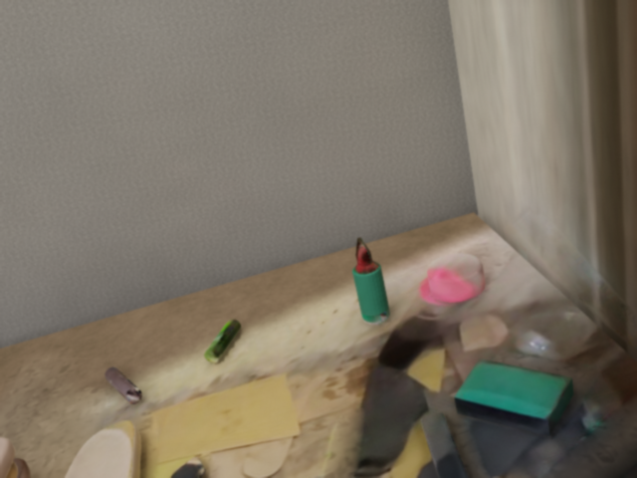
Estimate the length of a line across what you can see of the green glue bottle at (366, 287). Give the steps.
True span ≈ 4.1 cm
Endpoints: (356, 290), (384, 284)
Span in pixels = √((384 − 356)² + (290 − 284)²) = 29 px
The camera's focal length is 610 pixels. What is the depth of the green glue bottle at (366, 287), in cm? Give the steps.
Depth = focal length × true span ÷ span in pixels = 610 × 4.1 ÷ 29 = 86.2 cm
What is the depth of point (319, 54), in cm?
106.5
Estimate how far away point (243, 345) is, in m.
0.949
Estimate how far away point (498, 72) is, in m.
0.939
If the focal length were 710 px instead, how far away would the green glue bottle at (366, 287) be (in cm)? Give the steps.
Depth = focal length × true span ÷ span in pixels = 710 × 4.1 ÷ 29 = 100.4 cm
